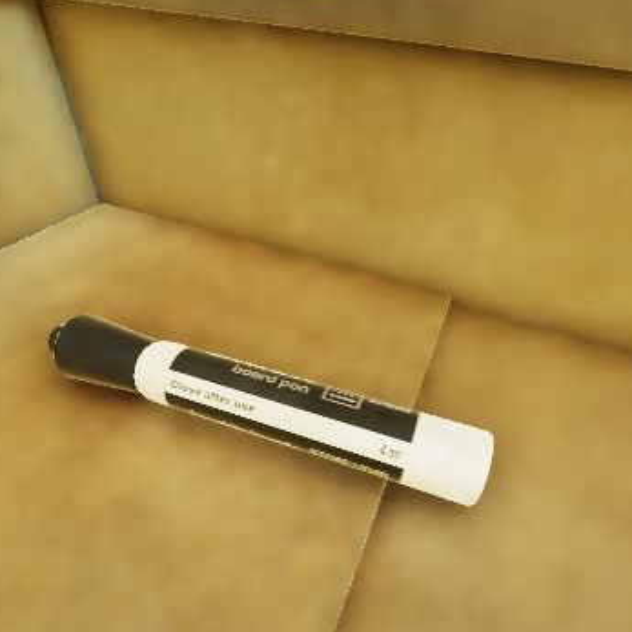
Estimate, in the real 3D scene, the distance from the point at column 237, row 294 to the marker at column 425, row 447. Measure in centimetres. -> approx 9.9cm
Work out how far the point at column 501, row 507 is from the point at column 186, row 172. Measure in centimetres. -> approx 17.8cm
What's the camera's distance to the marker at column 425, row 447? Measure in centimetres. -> It's 9.0cm away.
